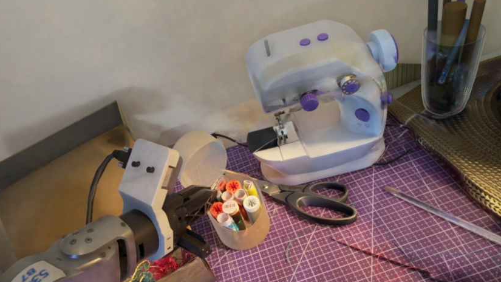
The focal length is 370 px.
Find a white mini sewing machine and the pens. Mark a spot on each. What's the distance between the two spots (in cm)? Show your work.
White mini sewing machine: pixel (305, 143), depth ≈ 48.8 cm
Pens: pixel (453, 19), depth ≈ 44.1 cm
Offset across the image ≈ 22.3 cm
Depth offset = 48.8 - 44.1 = 4.7 cm
Total distance = sqrt(offset across the image^2 + depth offset^2) = sqrt(22.3^2 + 4.7^2) = 22.8 cm
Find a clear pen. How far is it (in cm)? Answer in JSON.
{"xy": [495, 237], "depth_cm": 38.2}
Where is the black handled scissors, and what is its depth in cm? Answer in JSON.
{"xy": [290, 199], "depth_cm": 48.2}
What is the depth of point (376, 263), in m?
0.41
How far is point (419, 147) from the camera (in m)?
0.50
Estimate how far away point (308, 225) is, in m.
0.46
